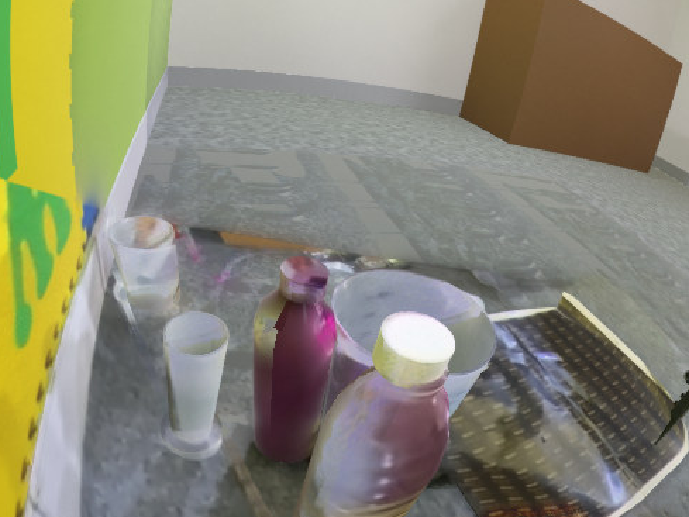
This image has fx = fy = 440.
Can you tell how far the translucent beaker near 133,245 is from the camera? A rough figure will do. 47cm
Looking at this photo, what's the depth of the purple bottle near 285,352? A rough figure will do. 26cm
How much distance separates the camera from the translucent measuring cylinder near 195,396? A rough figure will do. 29cm
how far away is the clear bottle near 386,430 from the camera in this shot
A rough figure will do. 16cm
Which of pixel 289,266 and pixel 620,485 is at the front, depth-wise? pixel 289,266
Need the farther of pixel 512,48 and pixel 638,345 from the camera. pixel 512,48
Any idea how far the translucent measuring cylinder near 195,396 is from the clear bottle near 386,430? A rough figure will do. 18cm
